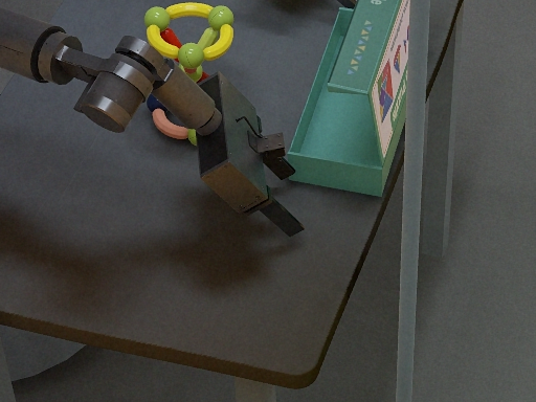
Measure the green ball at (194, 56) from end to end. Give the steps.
True size ≈ 3.4 cm
Endpoints: (177, 56), (204, 56)
Apparent size = 204 − 177 = 27 px
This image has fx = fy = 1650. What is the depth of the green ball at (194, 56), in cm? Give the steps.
Distance from the camera = focal length × true size / apparent size = 1650 × 3.4 / 27 = 207.8 cm
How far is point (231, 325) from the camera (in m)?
2.037
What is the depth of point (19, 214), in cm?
218.2
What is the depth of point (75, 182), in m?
2.219
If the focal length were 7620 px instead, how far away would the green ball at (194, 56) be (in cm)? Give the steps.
Distance from the camera = focal length × true size / apparent size = 7620 × 3.4 / 27 = 959.6 cm
